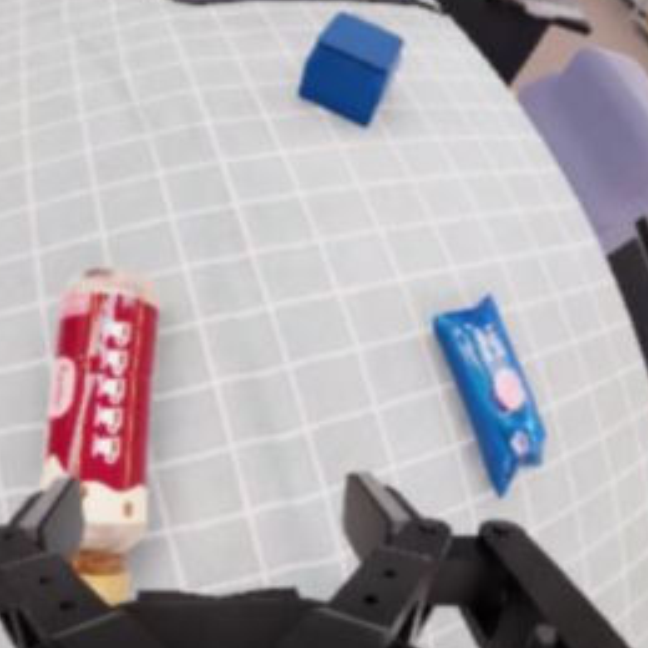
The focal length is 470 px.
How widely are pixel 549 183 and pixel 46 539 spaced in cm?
45.8

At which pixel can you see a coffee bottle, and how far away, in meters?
[105, 412], 0.191 meters

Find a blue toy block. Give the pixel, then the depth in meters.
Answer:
[355, 76], 0.315 meters

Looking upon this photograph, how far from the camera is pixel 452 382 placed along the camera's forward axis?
30.1cm

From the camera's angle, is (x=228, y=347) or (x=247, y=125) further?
(x=247, y=125)

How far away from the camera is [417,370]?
29.7 centimetres

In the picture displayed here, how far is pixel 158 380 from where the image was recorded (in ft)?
0.829

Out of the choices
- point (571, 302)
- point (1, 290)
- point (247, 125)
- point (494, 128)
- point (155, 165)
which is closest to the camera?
point (1, 290)

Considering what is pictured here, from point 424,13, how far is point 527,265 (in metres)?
0.321

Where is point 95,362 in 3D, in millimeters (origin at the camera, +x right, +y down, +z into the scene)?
(-105, 17, 196)

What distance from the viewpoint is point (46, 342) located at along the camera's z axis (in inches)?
9.52

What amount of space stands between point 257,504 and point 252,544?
23mm

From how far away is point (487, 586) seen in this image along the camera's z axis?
0.097m

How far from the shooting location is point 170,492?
23.5 cm

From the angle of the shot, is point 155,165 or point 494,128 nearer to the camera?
point 155,165

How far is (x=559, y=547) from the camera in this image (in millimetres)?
287

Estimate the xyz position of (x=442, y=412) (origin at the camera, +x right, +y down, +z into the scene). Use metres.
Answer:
(0.078, 0.055, 0.293)

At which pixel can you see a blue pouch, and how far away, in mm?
[477, 367], 275 mm

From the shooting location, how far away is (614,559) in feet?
0.975

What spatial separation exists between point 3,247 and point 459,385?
0.310 m
